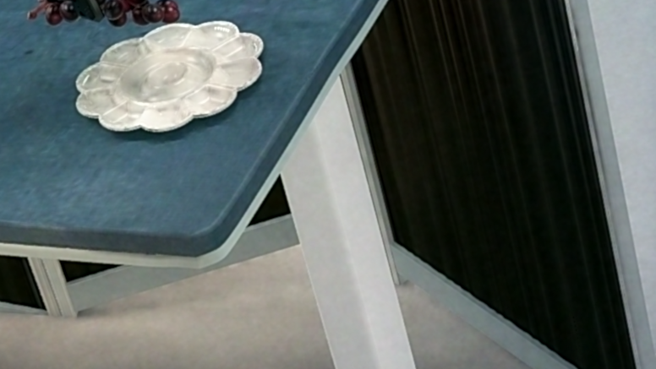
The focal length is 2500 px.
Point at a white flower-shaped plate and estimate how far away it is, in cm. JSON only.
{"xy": [117, 89], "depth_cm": 228.7}
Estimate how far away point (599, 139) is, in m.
2.520
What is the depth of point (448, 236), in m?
2.989
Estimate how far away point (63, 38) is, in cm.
241.5
